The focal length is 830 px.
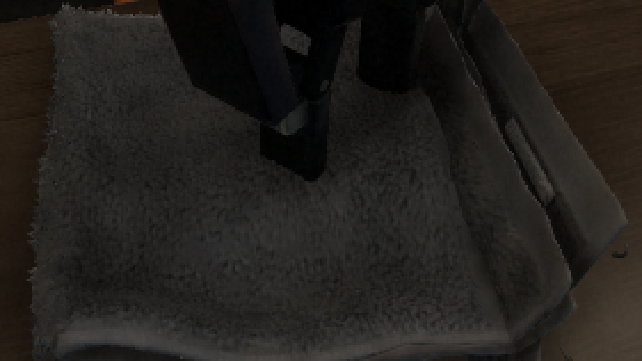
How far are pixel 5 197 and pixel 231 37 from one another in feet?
0.425

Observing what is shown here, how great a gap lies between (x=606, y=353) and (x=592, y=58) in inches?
5.91

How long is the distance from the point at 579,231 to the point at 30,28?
234mm

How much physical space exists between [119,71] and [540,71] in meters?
0.170

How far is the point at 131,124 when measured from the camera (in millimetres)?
289

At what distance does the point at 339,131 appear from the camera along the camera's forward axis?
0.293 meters

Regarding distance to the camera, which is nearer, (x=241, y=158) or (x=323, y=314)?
(x=323, y=314)

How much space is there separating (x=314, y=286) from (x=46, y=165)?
0.092 metres

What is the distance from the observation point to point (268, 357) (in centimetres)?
23.4

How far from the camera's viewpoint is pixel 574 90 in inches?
13.36

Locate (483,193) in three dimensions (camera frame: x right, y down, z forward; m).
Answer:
(0.053, 0.004, 0.265)

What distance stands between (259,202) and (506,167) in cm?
7.9

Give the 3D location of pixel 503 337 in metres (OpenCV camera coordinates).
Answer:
(0.055, 0.047, 0.246)

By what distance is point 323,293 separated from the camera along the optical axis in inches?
10.06

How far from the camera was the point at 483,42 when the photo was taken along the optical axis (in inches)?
12.43

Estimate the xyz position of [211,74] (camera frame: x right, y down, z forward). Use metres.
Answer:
(-0.028, -0.028, 0.219)

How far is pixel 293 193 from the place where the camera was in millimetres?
266

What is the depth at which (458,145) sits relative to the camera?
11.04 inches

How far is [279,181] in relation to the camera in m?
0.267
